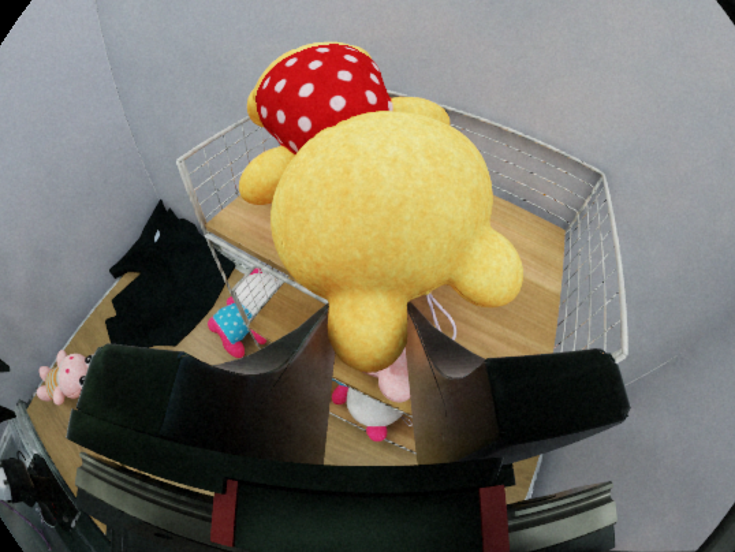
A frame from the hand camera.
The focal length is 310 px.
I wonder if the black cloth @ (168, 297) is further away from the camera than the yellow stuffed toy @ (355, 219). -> Yes
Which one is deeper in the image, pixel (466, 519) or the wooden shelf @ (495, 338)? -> wooden shelf @ (495, 338)
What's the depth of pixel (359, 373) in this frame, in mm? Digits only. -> 340
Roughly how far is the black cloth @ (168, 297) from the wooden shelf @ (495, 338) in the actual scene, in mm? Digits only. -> 726
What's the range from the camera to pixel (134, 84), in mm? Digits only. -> 438
